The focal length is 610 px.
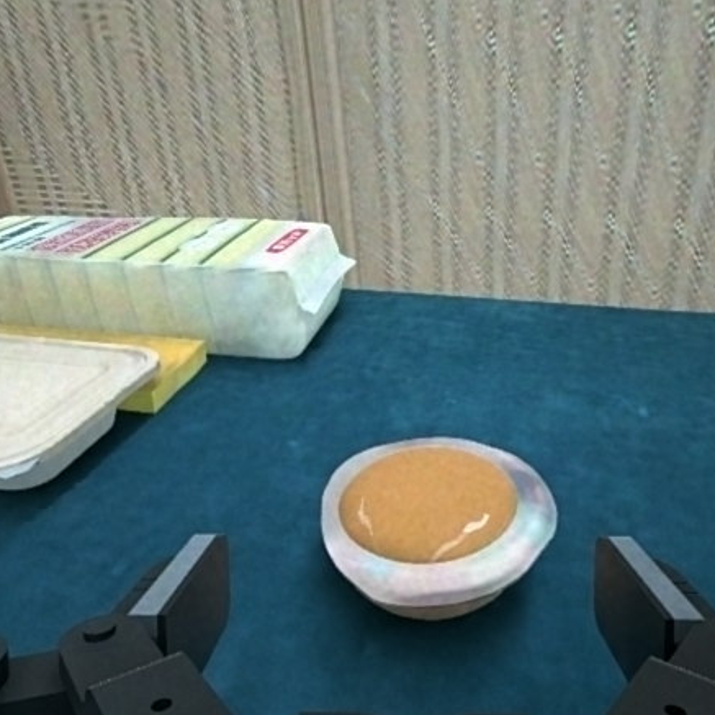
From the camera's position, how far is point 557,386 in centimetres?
36.7

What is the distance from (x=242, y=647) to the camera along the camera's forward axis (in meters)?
0.223

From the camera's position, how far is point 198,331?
42.8cm

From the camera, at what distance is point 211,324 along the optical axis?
1.381 ft

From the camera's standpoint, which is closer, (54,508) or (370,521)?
(370,521)

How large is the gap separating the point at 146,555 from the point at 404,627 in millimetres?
117

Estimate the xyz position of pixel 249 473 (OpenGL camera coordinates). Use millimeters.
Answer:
(-54, -59, -313)

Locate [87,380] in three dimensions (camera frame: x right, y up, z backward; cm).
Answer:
(-15.2, -1.3, -35.2)

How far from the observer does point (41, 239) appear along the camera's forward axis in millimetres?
474

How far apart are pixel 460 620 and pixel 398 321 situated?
27.5cm

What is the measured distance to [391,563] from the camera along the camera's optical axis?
0.204m

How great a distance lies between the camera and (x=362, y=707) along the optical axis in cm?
19.9

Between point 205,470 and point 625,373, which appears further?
point 625,373

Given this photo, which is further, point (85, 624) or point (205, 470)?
point (205, 470)

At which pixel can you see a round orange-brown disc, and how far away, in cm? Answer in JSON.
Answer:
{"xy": [377, 514], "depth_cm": 21.9}

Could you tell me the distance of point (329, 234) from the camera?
0.467 meters

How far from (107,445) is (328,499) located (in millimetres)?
163

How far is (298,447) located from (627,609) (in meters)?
0.228
